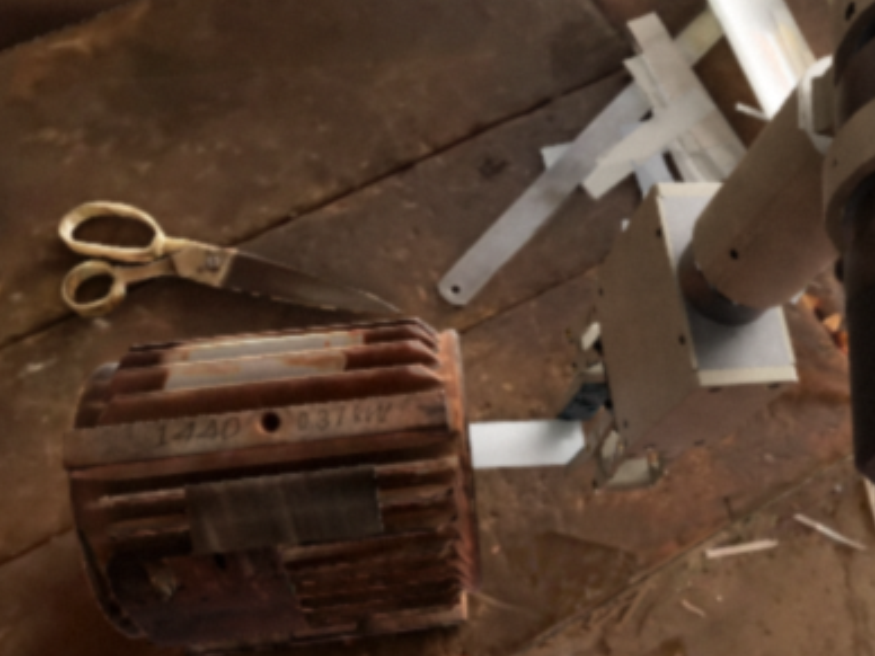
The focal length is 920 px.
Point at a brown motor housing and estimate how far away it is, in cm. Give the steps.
Pixel: (260, 515)
Endpoints: (72, 511), (473, 471)
Apparent size = √((473 - 72)² + (511 - 471)²) = 403 px
True size ≈ 17.4 cm
Distance from the camera = focal length × true size / apparent size = 920 × 17.4 / 403 = 39.7 cm
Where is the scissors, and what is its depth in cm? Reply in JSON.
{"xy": [242, 264], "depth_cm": 59.2}
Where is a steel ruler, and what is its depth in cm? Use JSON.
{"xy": [619, 111], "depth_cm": 65.5}
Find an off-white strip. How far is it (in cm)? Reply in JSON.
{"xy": [661, 43], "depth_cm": 67.2}
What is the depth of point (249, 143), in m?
0.630
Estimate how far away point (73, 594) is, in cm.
53.1
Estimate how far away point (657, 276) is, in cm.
34.0
